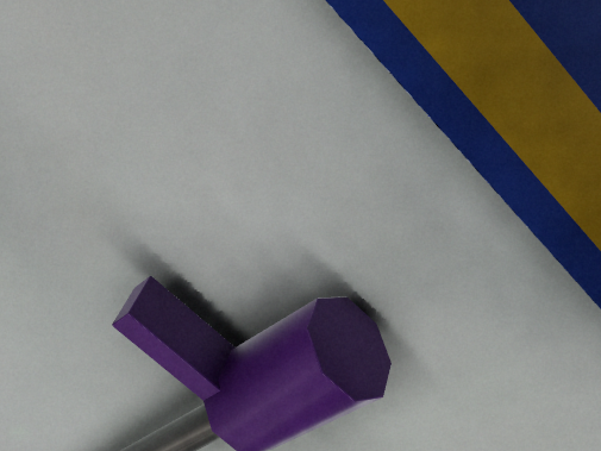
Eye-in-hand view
I want to know how far the point at (95, 145) is from the camera. Give it in cm.
12.8
For the point at (293, 400) and the point at (462, 79), which is farther from the camera?
point at (293, 400)
How far is it from the point at (539, 450) over to the purple-headed fastener at (287, 403) in cm?
4.8
From the camera's point of view, is the point at (493, 155) or the purple-headed fastener at (287, 403) farther away?
purple-headed fastener at (287, 403)
what depth is the point at (33, 226) at
Give it in cm.
14.0
